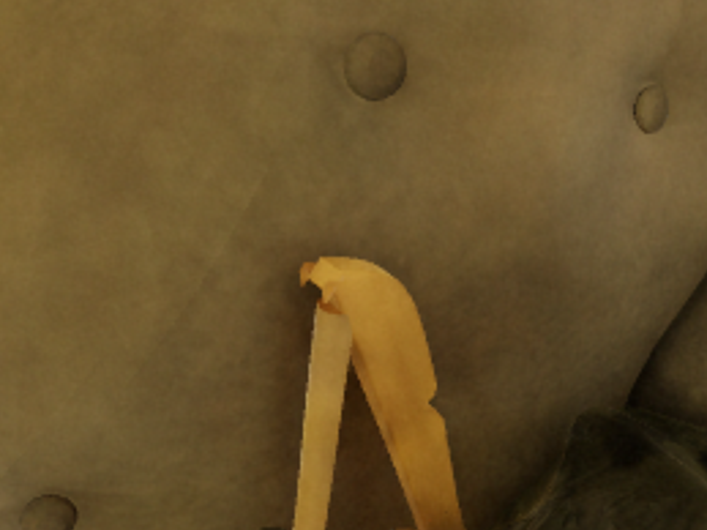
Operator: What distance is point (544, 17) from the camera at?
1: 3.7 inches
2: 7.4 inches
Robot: 2
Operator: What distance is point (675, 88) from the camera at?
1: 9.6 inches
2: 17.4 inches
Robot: 1
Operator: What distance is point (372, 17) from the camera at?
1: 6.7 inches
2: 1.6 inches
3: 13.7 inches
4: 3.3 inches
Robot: 1
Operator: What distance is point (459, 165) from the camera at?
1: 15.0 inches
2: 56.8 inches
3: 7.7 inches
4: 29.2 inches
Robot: 3
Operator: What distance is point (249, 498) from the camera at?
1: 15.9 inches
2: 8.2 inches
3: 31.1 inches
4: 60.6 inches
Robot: 2
